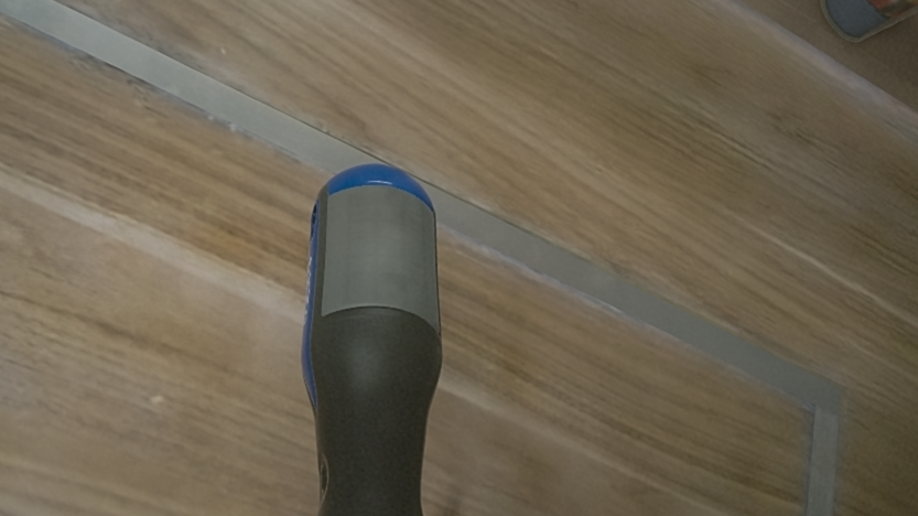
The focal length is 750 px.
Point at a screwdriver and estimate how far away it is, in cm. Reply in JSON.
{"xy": [387, 275], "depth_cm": 17.4}
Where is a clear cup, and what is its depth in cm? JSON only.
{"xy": [854, 11], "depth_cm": 72.2}
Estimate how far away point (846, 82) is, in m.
0.537
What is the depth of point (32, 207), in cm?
31.8
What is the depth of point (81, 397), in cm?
30.3
